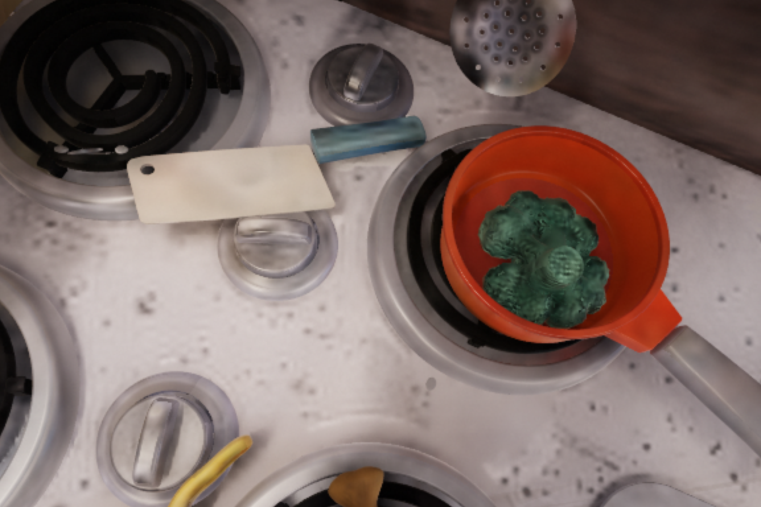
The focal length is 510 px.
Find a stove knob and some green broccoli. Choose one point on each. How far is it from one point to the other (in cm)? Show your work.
Stove knob: at (287, 240), depth ≈ 21.9 cm
Green broccoli: at (539, 227), depth ≈ 20.6 cm
Difference in the image plane ≈ 10.5 cm
Depth difference = 21.9 - 20.6 = 1.3 cm
Total distance = sqrt(difference in the image plane^2 + depth difference^2) = sqrt(10.5^2 + 1.3^2) = 10.6 cm
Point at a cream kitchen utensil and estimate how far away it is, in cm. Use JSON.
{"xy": [250, 178], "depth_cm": 22.8}
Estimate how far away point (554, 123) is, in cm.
27.1
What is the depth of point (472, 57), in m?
0.198
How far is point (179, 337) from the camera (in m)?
0.218
